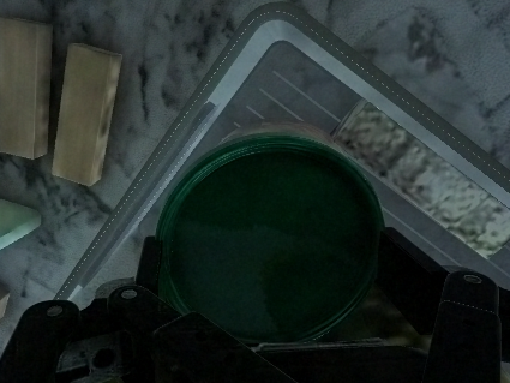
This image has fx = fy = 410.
fingertip-to-speckled box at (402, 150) displacement:
Right by 7.0 cm, up by 3.0 cm, forward by 3.2 cm.
the wooden block at (12, 71) gripper-relative location:
Left by 12.4 cm, up by 6.3 cm, forward by 8.6 cm.
